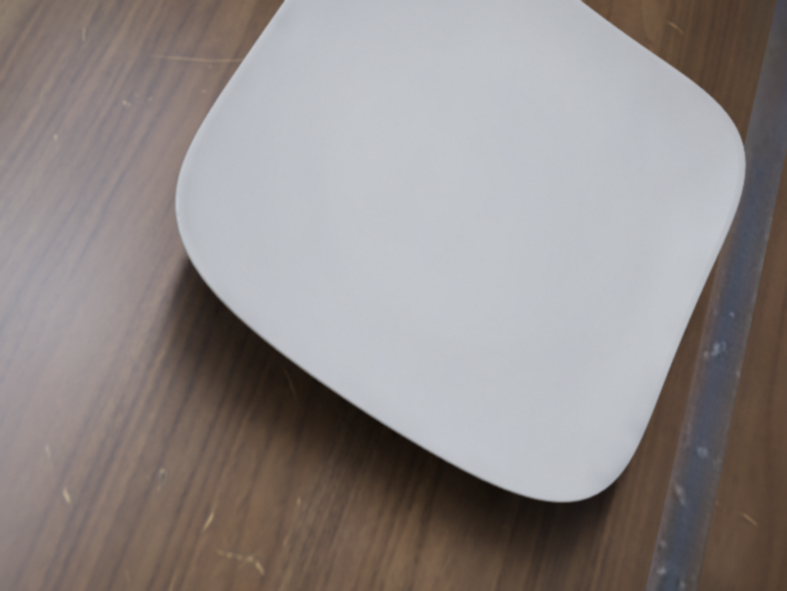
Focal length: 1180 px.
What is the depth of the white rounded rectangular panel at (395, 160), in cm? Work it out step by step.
Physical size ≈ 21.1 cm
Opposite edges: (238, 66), (683, 333)
Apparent size = √((683 − 238)² + (333 − 66)²) = 519 px
Distance = focal length × physical size / apparent size = 1180 × 21.1 / 519 = 48.0 cm
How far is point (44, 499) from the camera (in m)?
0.431
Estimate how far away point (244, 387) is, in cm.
47.0
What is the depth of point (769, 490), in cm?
52.8
